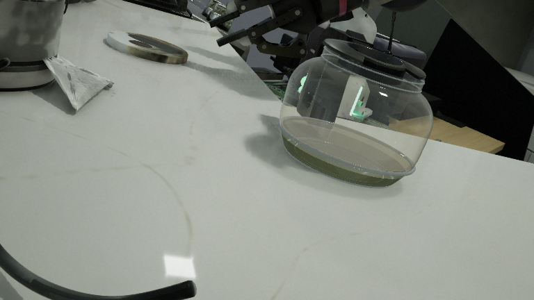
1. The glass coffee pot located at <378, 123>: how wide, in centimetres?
12.2 centimetres
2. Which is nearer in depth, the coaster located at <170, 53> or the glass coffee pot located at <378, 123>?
the glass coffee pot
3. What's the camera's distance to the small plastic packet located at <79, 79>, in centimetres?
46.6 centimetres
